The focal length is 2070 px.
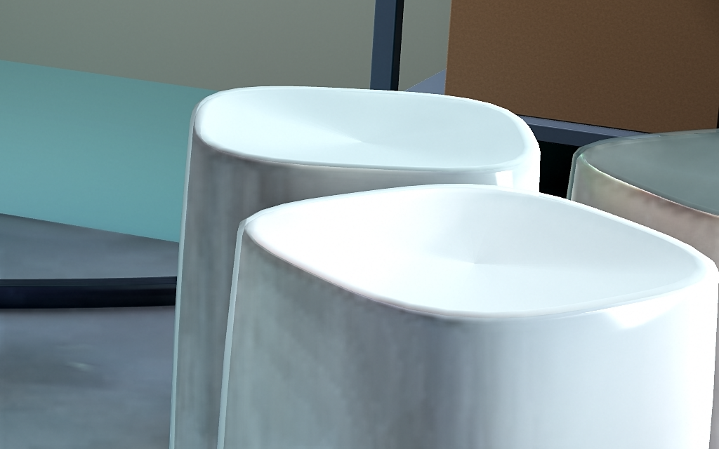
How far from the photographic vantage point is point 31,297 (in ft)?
1.90

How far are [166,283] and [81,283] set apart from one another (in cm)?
2.4

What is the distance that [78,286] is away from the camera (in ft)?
1.91

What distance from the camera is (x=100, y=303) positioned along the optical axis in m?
0.58

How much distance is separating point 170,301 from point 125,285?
0.01 metres

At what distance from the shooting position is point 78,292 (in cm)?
58.1

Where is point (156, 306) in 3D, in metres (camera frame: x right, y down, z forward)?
(-0.058, 0.023, 0.589)

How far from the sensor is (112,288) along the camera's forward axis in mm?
583

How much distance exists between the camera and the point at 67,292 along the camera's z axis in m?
0.58

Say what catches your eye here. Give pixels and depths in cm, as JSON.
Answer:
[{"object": "long black strip", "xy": [142, 296], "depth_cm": 58.6}]

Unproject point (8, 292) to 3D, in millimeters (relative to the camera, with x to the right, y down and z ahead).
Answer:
(-98, 19, 577)

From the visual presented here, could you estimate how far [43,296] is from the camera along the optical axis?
1.900ft

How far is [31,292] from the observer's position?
1.896 ft
